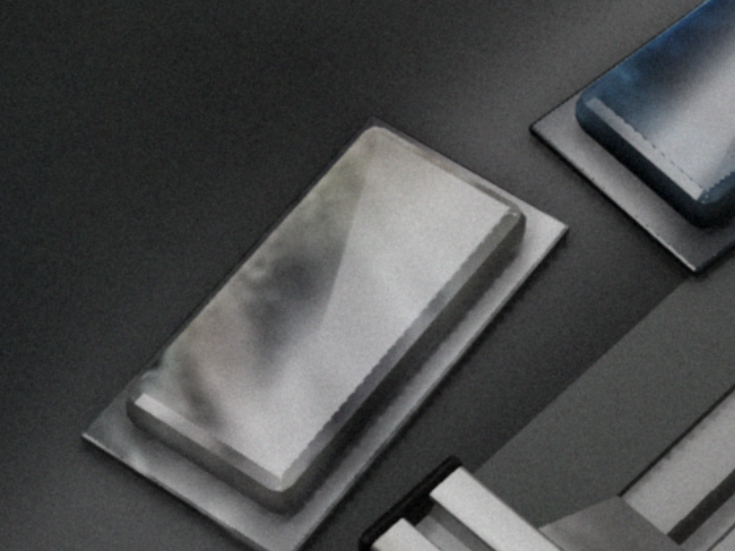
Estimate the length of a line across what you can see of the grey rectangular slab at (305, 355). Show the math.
Actual size ≈ 10.9 cm
Edges: (181, 503), (465, 166)
Size in pixels = √((465 - 181)² + (503 - 166)²) = 441 px
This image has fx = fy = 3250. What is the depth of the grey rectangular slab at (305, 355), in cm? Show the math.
Distance from the camera = focal length × actual size / size in pixels = 3250 × 10.9 / 441 = 80.3 cm
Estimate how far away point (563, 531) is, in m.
0.725
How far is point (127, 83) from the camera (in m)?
0.820
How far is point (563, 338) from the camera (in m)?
0.775
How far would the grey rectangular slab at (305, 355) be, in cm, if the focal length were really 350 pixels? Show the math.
Distance from the camera = focal length × actual size / size in pixels = 350 × 10.9 / 441 = 8.7 cm
